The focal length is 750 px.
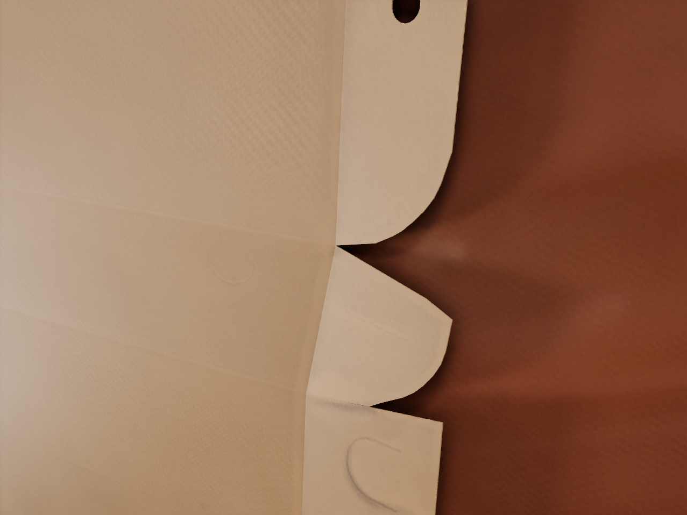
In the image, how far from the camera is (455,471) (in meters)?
0.213

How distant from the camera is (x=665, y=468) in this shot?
184 mm

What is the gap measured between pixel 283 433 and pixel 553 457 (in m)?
0.085

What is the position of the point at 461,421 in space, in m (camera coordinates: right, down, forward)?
(0.033, 0.046, 0.208)

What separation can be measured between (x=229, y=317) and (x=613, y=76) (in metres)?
0.133

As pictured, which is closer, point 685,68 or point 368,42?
point 685,68

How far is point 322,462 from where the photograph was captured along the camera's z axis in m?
0.230

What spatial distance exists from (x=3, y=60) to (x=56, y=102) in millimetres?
28

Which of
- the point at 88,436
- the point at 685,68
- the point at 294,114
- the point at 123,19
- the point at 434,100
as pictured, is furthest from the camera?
the point at 88,436

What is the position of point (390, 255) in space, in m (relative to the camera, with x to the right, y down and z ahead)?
(0.013, -0.001, 0.208)

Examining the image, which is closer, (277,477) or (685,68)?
(685,68)

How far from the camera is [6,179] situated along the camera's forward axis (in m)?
0.276

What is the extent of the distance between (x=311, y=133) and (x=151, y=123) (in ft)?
0.194

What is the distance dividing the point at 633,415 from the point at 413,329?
5.8 centimetres

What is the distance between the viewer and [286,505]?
0.243 metres

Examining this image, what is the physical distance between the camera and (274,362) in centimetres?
23.3

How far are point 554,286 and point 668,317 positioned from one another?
2.7 cm

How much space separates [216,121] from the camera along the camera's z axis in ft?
0.736

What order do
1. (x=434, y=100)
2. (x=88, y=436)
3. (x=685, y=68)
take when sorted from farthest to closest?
(x=88, y=436)
(x=434, y=100)
(x=685, y=68)

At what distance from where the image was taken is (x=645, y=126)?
170 mm

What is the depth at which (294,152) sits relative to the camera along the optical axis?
21.3cm

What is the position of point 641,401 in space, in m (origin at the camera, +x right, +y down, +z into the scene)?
(0.073, 0.035, 0.183)

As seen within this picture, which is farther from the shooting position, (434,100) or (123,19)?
(123,19)
